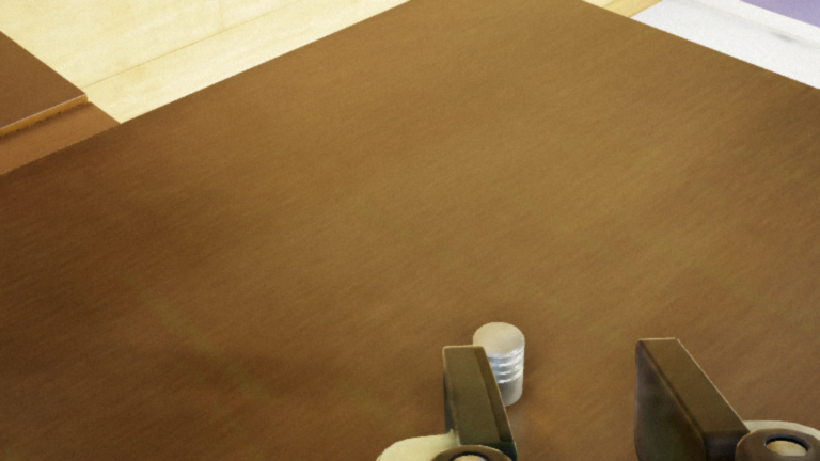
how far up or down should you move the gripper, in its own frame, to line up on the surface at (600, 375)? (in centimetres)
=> The gripper should go 2.0 centimetres down.
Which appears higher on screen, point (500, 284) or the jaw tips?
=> Point (500, 284) is higher in the frame.
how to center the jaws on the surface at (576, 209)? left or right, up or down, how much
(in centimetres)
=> 2.4 centimetres right and 0.4 centimetres up, roughly.
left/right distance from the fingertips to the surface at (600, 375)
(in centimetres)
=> Looks like 2.0 centimetres right.
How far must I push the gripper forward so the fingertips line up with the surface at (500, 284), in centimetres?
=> Approximately 8.6 centimetres.
